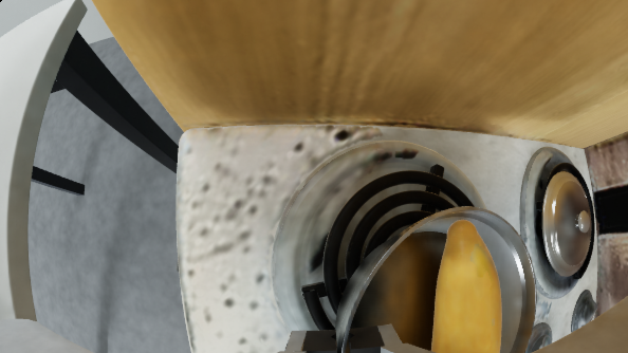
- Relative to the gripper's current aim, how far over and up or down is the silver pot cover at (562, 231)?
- 0.159 m right and 0.028 m up to line up with the silver pot cover at (562, 231).
